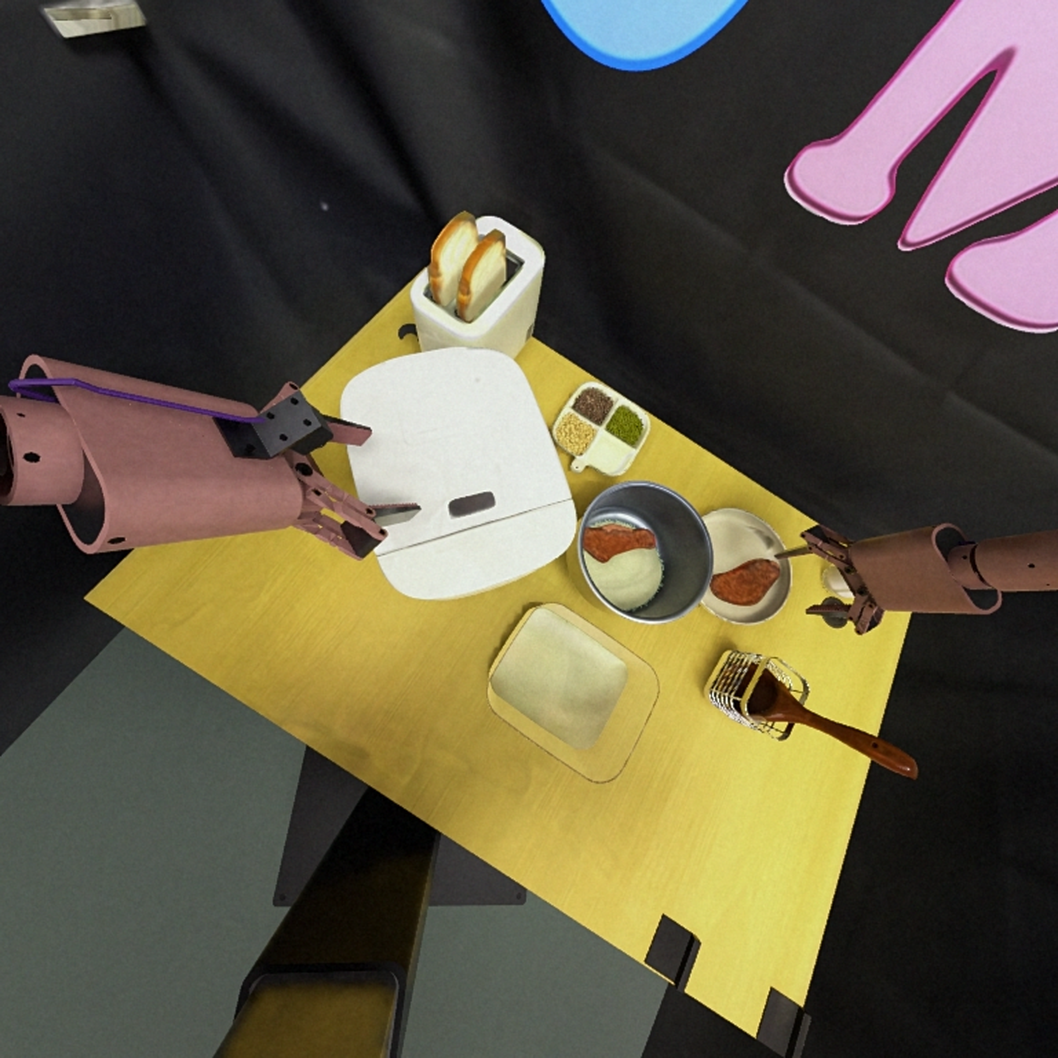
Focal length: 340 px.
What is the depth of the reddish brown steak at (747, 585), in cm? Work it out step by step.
Real size ≈ 7.2 cm
Edge pixels: (739, 565), (755, 604)
Apparent size = √((755 - 739)² + (604 - 565)²) = 42 px
Distance = focal length · real size / apparent size = 340 · 7.2 / 42 = 58.3 cm
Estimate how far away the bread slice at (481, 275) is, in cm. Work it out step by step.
Real size ≈ 11.8 cm
Edge pixels: (457, 312), (505, 240)
Apparent size = √((505 - 457)² + (312 - 240)²) = 87 px
Distance = focal length · real size / apparent size = 340 · 11.8 / 87 = 46.1 cm
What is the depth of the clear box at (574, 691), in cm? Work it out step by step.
Real size ≈ 21.4 cm
Edge pixels: (504, 644), (640, 735)
Apparent size = √((640 - 504)² + (735 - 644)²) = 164 px
Distance = focal length · real size / apparent size = 340 · 21.4 / 164 = 44.4 cm
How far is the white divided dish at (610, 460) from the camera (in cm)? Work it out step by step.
Real size ≈ 16.3 cm
Edge pixels: (562, 410), (634, 458)
Apparent size = √((634 - 562)² + (458 - 410)²) = 87 px
Distance = focal length · real size / apparent size = 340 · 16.3 / 87 = 63.7 cm
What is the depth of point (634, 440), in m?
0.650
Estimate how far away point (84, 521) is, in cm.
14.2
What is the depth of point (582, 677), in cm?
51.4
